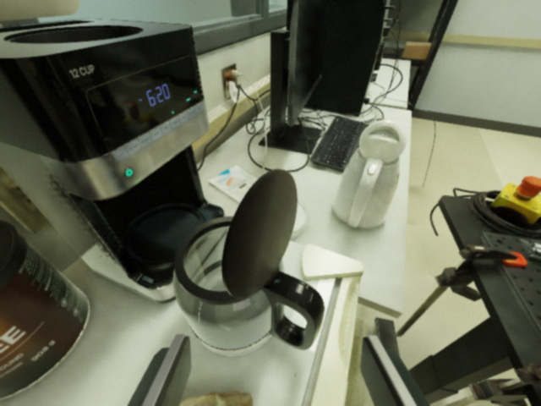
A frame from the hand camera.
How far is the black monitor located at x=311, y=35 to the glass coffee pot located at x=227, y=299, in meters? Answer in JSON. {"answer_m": 0.855}
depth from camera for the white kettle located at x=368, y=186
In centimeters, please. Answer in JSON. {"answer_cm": 55.0}
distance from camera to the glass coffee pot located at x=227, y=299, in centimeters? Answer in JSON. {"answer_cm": 24.3}
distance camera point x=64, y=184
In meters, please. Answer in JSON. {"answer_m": 0.244}
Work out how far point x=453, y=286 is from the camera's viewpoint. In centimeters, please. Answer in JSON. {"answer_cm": 53.3}
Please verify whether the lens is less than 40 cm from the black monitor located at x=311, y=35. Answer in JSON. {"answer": false}
